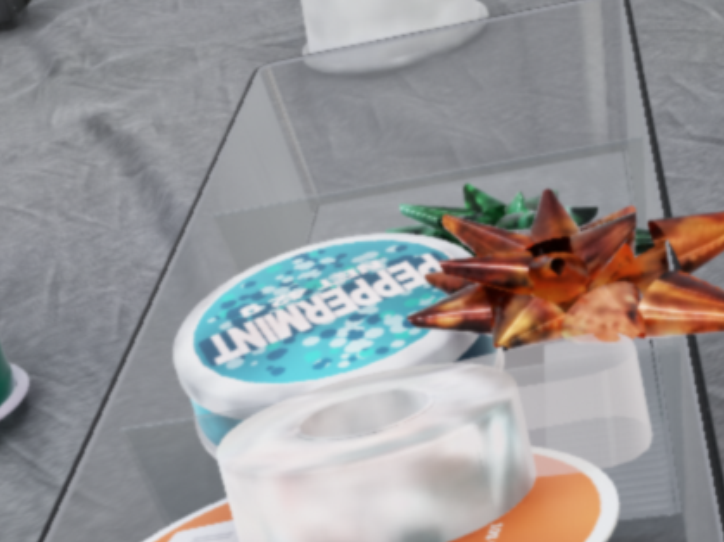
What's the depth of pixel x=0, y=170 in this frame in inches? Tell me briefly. Looks like 26.5 inches.
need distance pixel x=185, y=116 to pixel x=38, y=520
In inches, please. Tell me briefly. ~12.0 inches
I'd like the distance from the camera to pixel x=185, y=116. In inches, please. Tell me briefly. Estimated at 26.5 inches.
